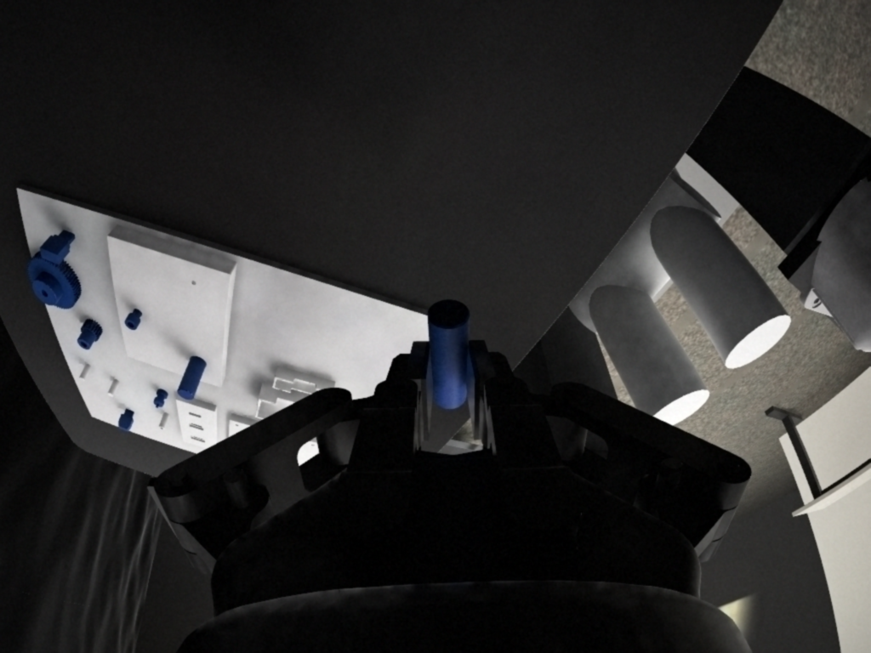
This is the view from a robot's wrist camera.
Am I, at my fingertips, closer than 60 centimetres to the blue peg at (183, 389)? Yes.
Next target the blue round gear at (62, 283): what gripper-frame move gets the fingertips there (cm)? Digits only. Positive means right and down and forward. (-33.1, -2.1, +10.7)
